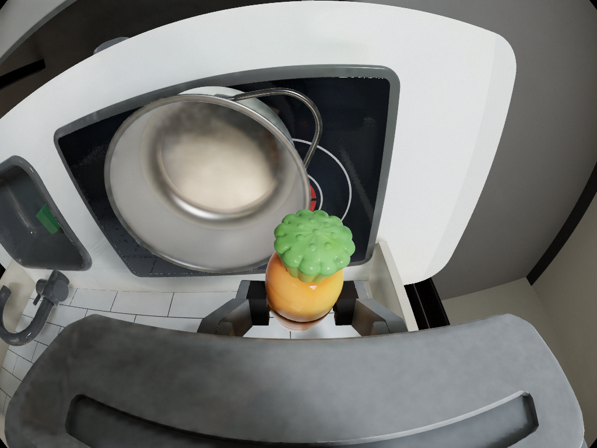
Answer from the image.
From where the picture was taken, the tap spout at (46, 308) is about 21.8 centimetres away.
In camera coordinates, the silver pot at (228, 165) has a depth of 17.2 centimetres.
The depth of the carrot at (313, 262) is 8.6 centimetres.
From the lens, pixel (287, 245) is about 9.0 centimetres away.
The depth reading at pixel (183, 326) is 25.2 centimetres.
